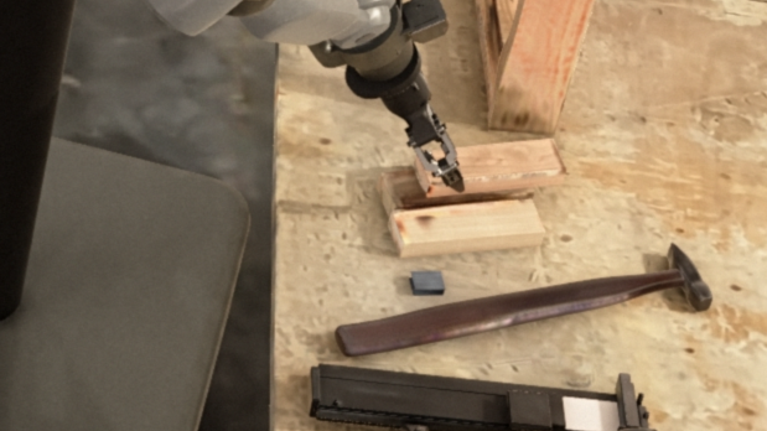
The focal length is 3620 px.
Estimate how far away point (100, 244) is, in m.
4.329
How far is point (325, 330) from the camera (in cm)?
364.1
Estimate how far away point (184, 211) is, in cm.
439.9
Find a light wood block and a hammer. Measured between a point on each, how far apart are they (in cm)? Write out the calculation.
Light wood block: pixel (444, 237), depth ≈ 373.6 cm
Hammer: pixel (457, 322), depth ≈ 366.2 cm
Offset in the image plane ≈ 8.8 cm
Depth offset = 373.6 - 366.2 = 7.4 cm
Total distance = √(offset in the image plane² + depth offset²) = √(8.8² + 7.4²) = 11.5 cm
